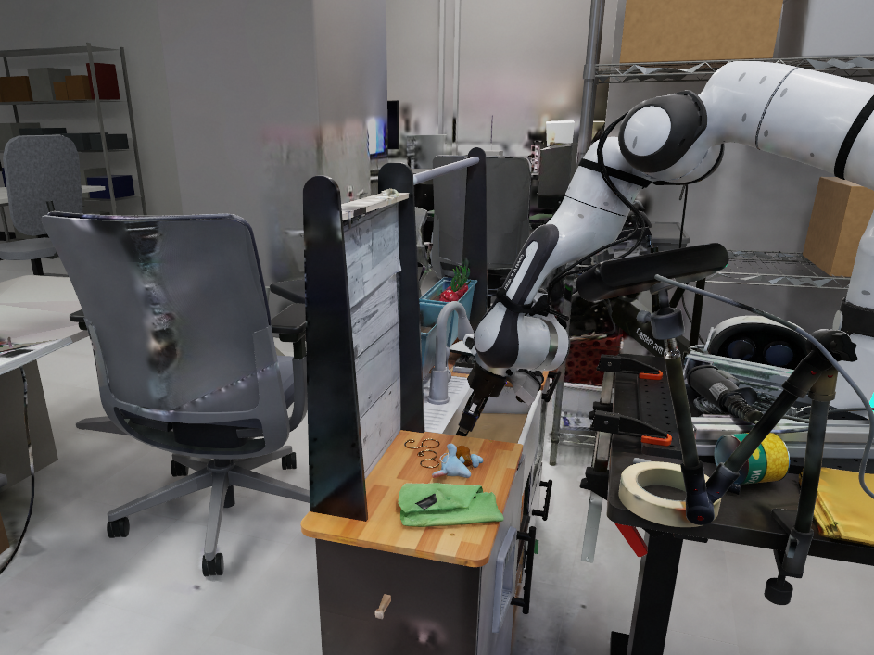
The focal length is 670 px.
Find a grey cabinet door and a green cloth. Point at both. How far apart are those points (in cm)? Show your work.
Grey cabinet door: at (492, 593), depth ≈ 116.4 cm
Green cloth: at (437, 510), depth ≈ 107.8 cm
Offset in the image plane ≈ 18.9 cm
Depth offset = 116.4 - 107.8 = 8.6 cm
Total distance = √(offset in the image plane² + depth offset²) = √(18.9² + 8.6²) = 20.8 cm
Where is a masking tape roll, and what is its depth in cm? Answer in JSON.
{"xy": [635, 472], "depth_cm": 83.7}
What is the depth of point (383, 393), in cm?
124.6
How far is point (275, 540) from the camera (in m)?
2.016
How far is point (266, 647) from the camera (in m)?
1.608
